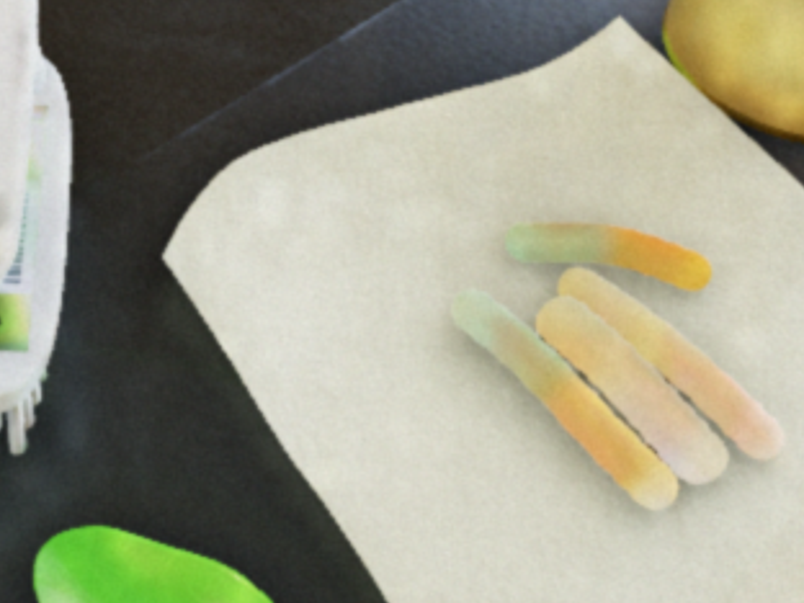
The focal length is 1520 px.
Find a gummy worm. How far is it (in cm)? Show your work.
Pixel: (645, 478)
Edge pixels: (461, 293), (672, 500)
Apparent size = √((672 − 461)² + (500 − 293)²) = 296 px
Real size ≈ 6.7 cm
Distance = focal length × real size / apparent size = 1520 × 6.7 / 296 = 34.4 cm
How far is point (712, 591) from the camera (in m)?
0.32
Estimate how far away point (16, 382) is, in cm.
30.8
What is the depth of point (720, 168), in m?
0.41
